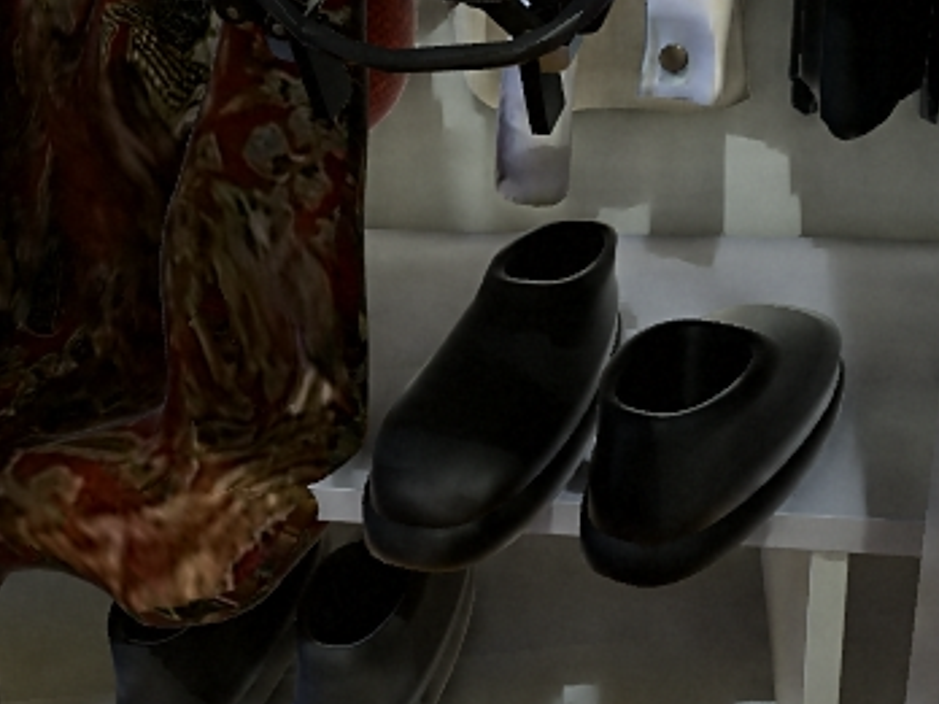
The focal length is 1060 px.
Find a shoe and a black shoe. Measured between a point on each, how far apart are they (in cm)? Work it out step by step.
Shoe: at (387, 681), depth ≈ 59.1 cm
Black shoe: at (451, 457), depth ≈ 44.4 cm
Gap across the image ≈ 16.0 cm
Depth gap = 59.1 − 44.4 = 14.7 cm
Total distance = √(gap across the image² + depth gap²) = √(16.0² + 14.7²) = 21.7 cm
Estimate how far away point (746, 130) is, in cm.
78.7
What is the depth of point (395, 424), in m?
0.471
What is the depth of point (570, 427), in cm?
49.5
